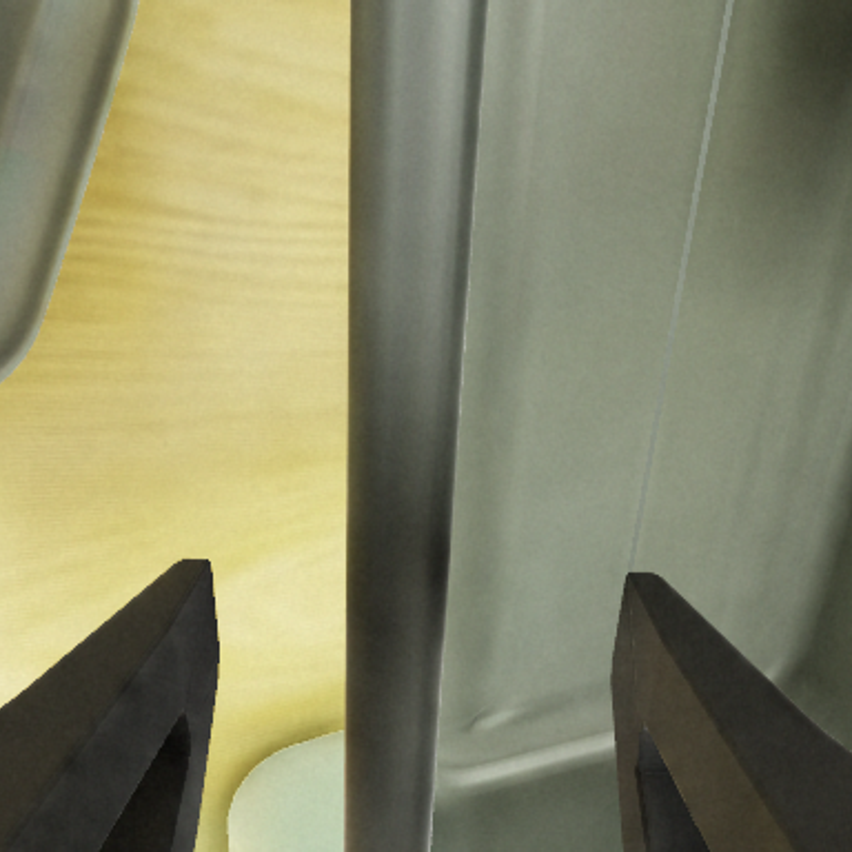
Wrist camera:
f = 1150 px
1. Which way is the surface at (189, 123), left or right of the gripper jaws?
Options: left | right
left
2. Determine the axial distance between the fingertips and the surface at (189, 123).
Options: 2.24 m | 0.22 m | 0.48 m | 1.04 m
0.22 m
